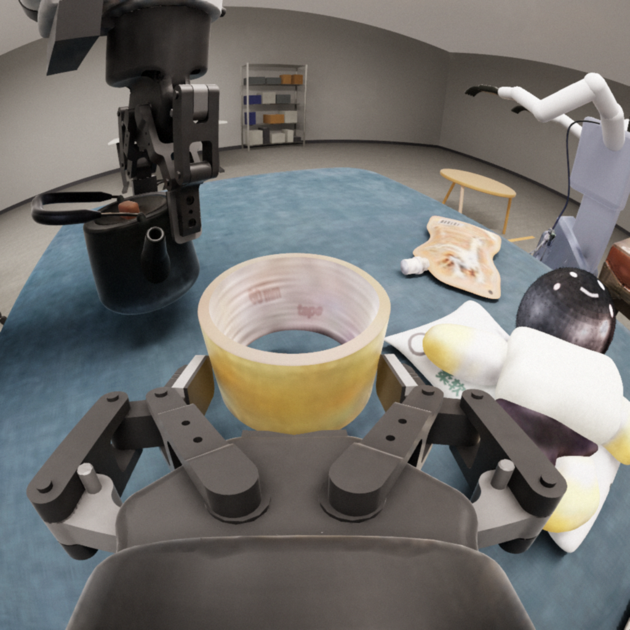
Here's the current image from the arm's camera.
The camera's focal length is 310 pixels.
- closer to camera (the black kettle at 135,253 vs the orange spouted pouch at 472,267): the black kettle
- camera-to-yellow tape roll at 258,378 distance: 11.7 centimeters
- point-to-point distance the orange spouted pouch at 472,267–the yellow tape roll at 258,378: 28.1 centimeters
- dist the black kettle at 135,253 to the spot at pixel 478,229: 42.1 centimeters
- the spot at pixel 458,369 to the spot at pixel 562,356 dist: 6.6 centimeters
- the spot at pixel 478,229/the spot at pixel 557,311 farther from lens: the spot at pixel 478,229
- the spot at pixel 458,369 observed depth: 17.5 centimeters
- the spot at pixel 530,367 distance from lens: 13.6 centimeters
